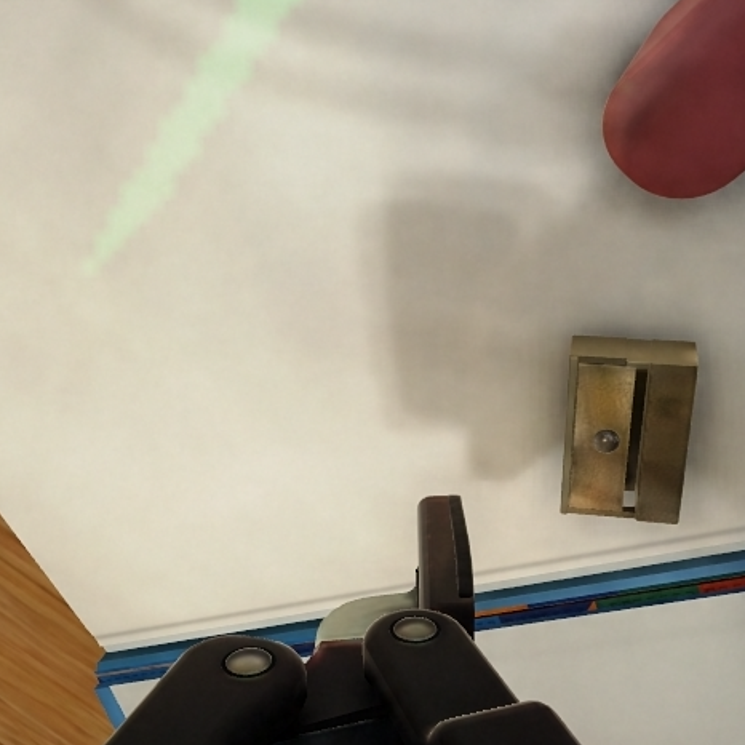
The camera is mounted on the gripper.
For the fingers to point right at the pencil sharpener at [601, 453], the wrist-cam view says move up.
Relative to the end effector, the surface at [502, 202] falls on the left.
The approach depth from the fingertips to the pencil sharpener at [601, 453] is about 0.5 inches.
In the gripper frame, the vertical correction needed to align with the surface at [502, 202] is 2.1 inches up.
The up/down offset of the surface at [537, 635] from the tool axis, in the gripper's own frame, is 1.3 inches down.
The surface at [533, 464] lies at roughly 7.5 inches from the camera.
